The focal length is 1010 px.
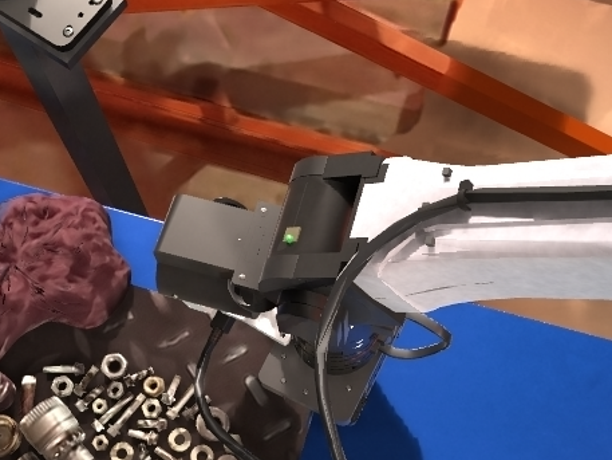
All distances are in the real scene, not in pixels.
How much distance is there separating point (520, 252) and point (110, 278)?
417 millimetres

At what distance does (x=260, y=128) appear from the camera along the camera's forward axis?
188.8 cm

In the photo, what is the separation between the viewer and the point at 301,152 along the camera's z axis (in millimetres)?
1864

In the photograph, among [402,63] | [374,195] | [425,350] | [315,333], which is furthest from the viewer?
[402,63]

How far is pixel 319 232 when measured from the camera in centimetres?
48.0

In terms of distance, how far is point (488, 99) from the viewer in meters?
1.711

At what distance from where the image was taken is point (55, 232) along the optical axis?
2.492 ft

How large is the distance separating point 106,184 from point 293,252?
795mm

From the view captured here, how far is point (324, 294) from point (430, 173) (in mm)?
78

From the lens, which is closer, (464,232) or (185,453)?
(464,232)

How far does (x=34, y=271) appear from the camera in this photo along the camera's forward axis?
29.15 inches

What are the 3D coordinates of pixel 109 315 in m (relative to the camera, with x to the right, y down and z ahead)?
(-0.149, 0.065, 0.757)

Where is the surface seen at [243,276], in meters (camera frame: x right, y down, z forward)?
(-0.034, 0.025, 0.537)

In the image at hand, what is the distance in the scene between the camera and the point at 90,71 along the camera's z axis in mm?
1927

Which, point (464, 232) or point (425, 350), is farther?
point (425, 350)

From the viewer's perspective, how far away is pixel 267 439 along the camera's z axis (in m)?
0.729

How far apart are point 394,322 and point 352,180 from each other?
0.072m

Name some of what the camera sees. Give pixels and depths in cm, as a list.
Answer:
- stepped metal cylinder [52, 440]: 70.4 cm
- maroon rag [46, 240]: 75.5 cm
